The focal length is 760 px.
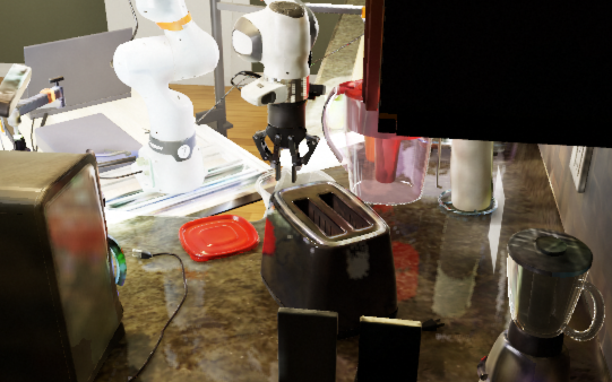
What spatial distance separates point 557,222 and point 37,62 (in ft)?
5.201

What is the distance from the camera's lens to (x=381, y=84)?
31.14 inches

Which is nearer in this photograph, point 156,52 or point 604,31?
point 604,31

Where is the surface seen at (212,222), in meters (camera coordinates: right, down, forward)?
(-0.204, 0.068, 1.647)

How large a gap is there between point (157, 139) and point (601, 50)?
1.301 m

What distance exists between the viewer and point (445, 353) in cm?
127.5

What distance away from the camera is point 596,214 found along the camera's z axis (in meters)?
1.386

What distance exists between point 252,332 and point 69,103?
1.462m

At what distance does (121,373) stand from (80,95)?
4.874 feet

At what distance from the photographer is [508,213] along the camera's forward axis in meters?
1.695

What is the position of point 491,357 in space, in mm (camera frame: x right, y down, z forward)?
(268, 242, 1119)

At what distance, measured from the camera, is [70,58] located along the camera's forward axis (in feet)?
7.823

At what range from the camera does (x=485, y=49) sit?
760mm

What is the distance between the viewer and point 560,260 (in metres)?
1.000

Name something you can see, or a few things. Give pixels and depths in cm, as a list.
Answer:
- red container lid [222,243]: 155.9 cm
- steel coffee maker [28,297]: 104.8 cm
- blender jug [546,263]: 99.2 cm
- white paper towel roll [468,170]: 164.6 cm

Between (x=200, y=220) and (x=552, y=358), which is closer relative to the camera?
(x=552, y=358)

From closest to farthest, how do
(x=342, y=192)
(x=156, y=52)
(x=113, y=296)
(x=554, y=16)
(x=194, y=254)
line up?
(x=554, y=16) → (x=113, y=296) → (x=342, y=192) → (x=194, y=254) → (x=156, y=52)

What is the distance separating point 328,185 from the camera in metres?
1.408
